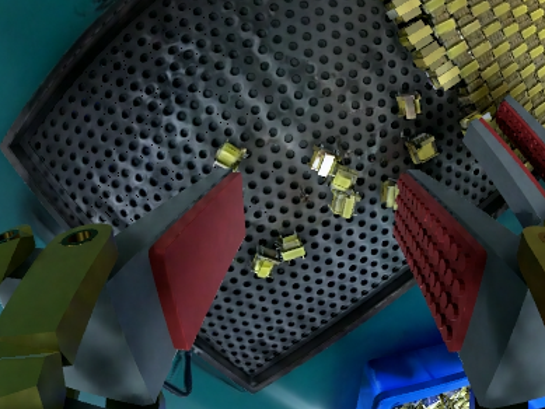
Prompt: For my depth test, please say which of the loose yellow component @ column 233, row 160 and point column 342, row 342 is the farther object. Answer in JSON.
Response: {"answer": "point column 342, row 342"}

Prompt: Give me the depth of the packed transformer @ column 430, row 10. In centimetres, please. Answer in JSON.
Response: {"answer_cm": 15.9}

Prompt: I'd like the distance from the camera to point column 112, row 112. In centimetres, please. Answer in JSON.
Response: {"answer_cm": 18.3}

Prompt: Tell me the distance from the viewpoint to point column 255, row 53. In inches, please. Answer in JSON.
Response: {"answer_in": 7.0}

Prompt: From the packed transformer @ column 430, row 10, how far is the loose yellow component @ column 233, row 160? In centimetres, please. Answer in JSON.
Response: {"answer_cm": 14.8}

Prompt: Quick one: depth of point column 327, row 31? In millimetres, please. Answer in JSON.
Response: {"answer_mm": 175}

